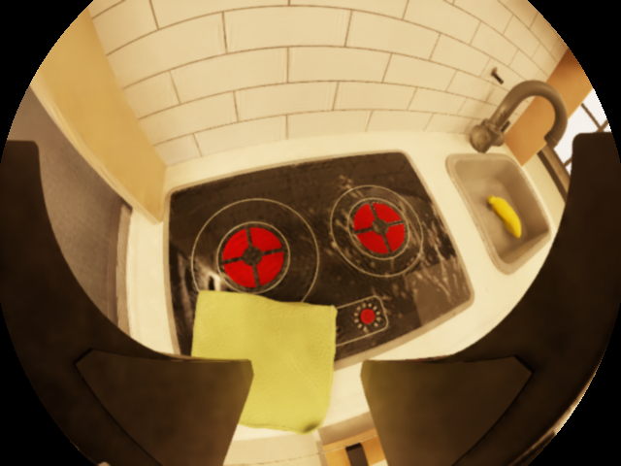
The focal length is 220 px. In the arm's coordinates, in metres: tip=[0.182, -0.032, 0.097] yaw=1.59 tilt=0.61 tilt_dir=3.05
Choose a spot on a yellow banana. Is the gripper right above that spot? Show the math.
Yellow banana: at (513, 223)
Where the gripper would land: (302, 356)
Error right in the picture: about 0.380 m
Error up in the picture: about 0.151 m
Picture right, in the arm's axes = (cos(yaw), sin(yaw)) = (cos(1.59), sin(1.59)) = (-0.019, 1.000)
Picture up, in the arm's axes = (-sin(yaw), cos(yaw)) = (-1.000, -0.019)
Move = error right * picture right + error up * picture up = 0.380 * (-0.019, 1.000) + 0.151 * (-1.000, -0.019) = (-0.158, 0.377) m
New position = tip + move = (0.182, -0.032) + (-0.158, 0.377) = (0.024, 0.345) m
Length of the move = sqrt((-0.158)^2 + 0.377^2) = 0.409 m
Lined up (within 0.02 m)? 0.409 >= 0.02, so no
